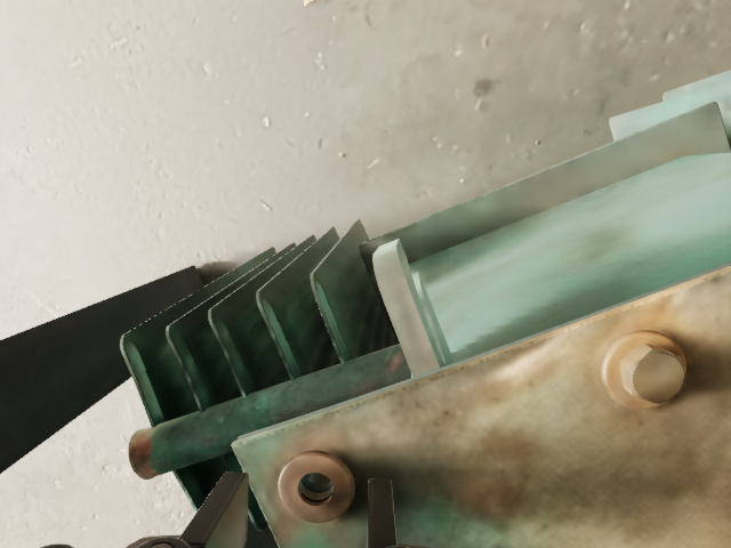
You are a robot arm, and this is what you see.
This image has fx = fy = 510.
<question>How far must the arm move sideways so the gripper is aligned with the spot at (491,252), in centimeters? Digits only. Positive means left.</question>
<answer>-13.5</answer>
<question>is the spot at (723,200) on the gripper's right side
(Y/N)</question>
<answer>Y.</answer>
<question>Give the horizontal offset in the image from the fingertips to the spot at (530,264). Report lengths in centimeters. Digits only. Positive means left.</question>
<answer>-14.4</answer>
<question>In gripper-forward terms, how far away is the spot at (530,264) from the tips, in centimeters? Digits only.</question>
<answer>26.5</answer>
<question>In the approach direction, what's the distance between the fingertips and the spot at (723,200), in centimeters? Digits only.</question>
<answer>22.7</answer>
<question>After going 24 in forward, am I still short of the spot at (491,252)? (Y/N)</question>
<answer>N.</answer>
